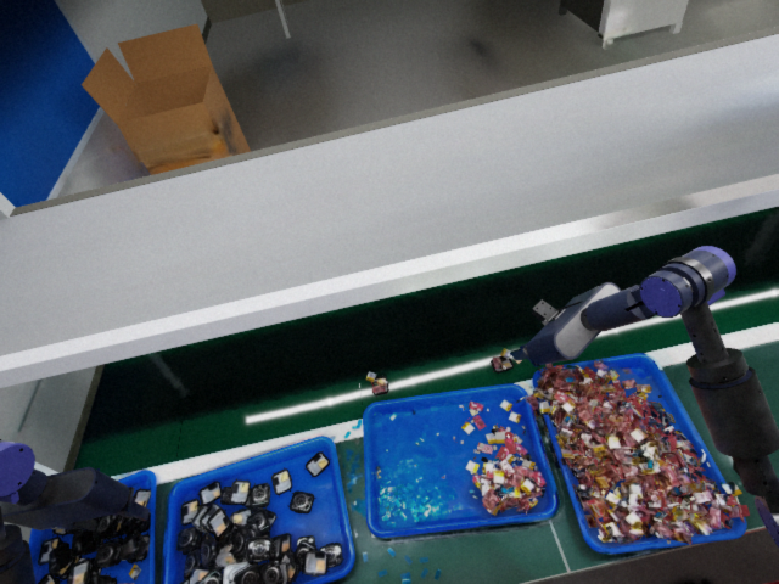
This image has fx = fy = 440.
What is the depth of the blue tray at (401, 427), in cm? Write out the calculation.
Real size: about 33.6 cm
Edge pixels: (364, 471), (545, 449)
Size in pixels = sqrt((545 - 364)^2 + (471 - 449)^2) = 182 px
Depth = focal length * real size / size in pixels = 440 * 33.6 / 182 = 81.2 cm
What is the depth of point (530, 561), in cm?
72.8
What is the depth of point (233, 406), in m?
1.001
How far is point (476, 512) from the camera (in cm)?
77.7
